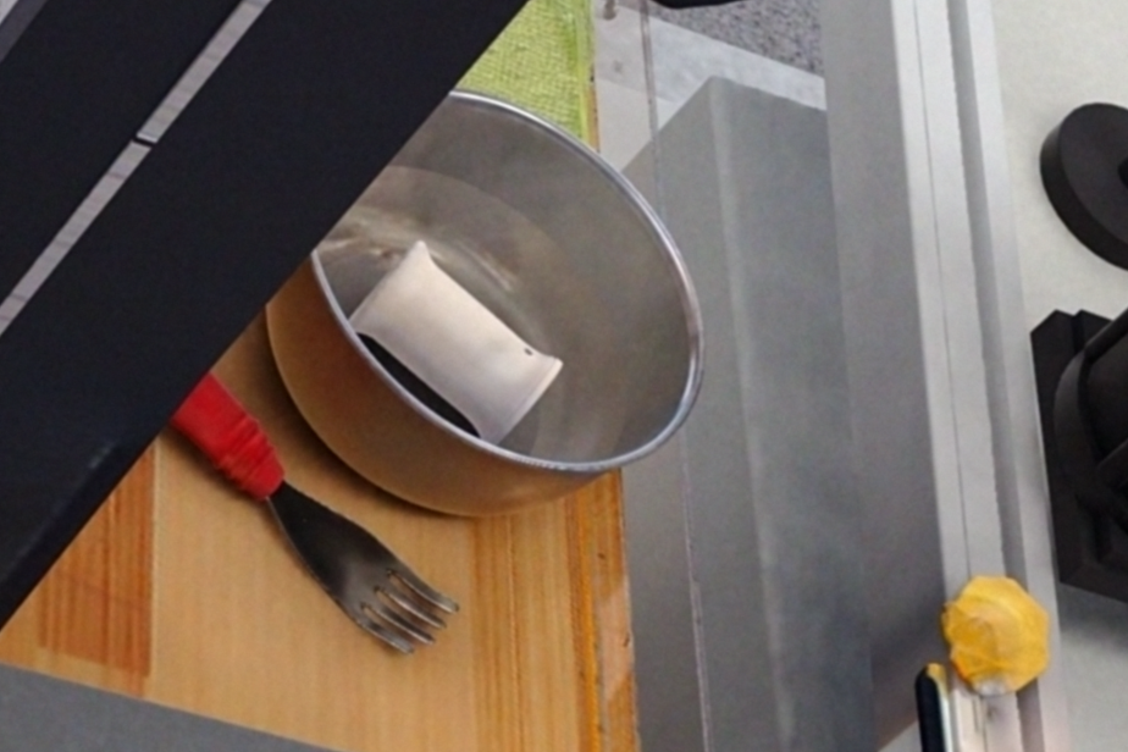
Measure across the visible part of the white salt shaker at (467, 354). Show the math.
Actual size ~ 5.1 cm
Endpoints: (381, 280), (529, 407)
Apparent size = sqrt((529 - 381)**2 + (407 - 280)**2) = 195 px
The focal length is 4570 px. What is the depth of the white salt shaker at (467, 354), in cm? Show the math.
Depth = focal length * actual size / apparent size = 4570 * 5.1 / 195 = 119.5 cm
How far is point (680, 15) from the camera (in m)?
2.245
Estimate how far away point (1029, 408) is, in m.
1.349
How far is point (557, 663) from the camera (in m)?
1.189
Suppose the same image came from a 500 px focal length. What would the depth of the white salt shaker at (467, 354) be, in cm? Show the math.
Depth = focal length * actual size / apparent size = 500 * 5.1 / 195 = 13.1 cm
